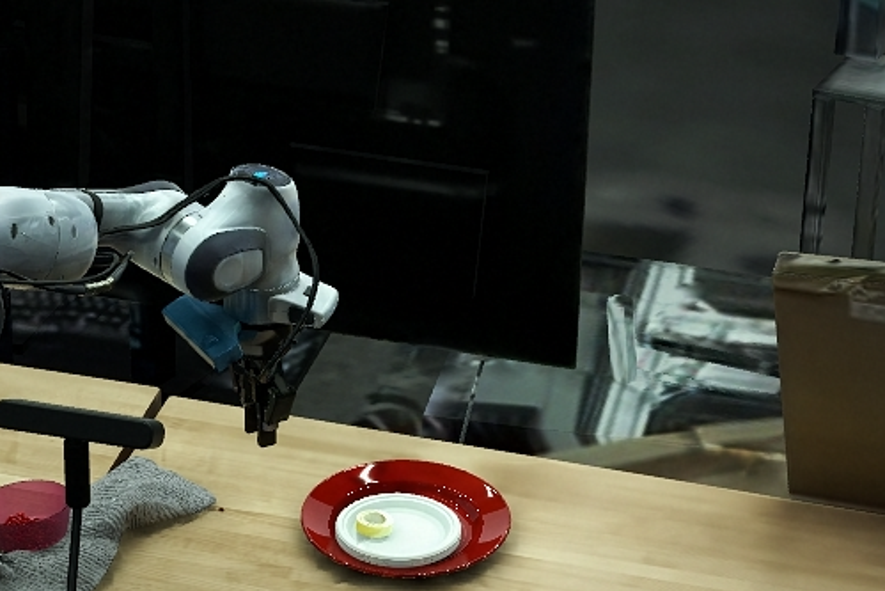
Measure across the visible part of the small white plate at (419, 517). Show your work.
True size ≈ 15.5 cm
Edge pixels: (335, 530), (461, 530)
Apparent size = 461 − 335 = 126 px
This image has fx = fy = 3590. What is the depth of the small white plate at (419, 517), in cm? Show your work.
Depth = focal length × true size / apparent size = 3590 × 15.5 / 126 = 441.6 cm
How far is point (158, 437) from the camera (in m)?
3.640
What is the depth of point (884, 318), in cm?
432.4
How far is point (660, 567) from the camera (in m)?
4.414
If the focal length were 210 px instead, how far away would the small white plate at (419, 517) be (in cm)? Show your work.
Depth = focal length × true size / apparent size = 210 × 15.5 / 126 = 25.8 cm
